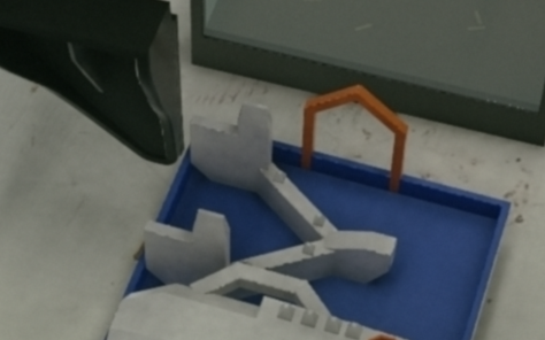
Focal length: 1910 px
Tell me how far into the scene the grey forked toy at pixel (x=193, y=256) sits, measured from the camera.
about 663 mm
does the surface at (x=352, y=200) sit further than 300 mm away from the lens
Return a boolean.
true
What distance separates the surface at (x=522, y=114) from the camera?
about 733 mm
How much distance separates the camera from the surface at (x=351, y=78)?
about 745 mm
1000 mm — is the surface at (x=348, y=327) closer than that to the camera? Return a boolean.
true
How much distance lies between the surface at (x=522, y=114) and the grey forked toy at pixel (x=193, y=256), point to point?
about 151 mm
